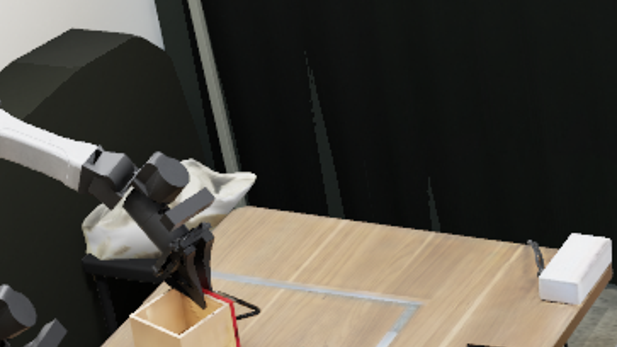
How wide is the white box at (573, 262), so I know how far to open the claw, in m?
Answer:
0.08 m
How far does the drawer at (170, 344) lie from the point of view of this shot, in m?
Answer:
4.01 m
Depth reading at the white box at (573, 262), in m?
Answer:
4.22 m
